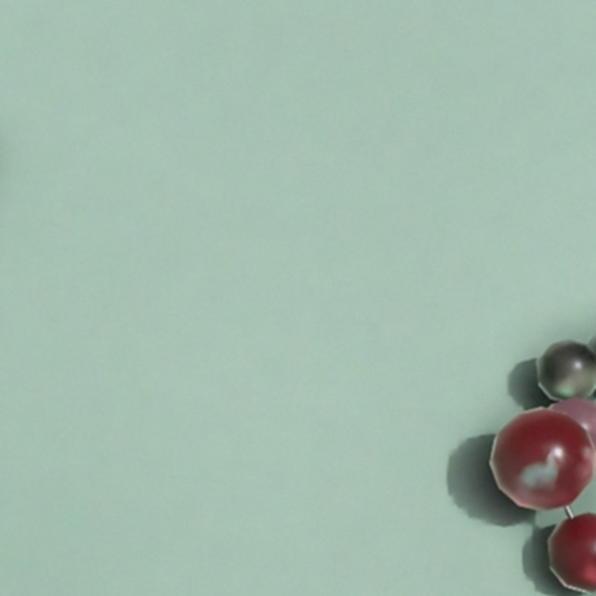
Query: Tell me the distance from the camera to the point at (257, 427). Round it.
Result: 5 inches
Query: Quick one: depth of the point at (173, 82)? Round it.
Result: 6 inches
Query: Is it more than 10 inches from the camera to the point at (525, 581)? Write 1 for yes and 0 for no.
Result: 0
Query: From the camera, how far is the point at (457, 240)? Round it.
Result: 6 inches
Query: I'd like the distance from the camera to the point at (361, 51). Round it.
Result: 6 inches
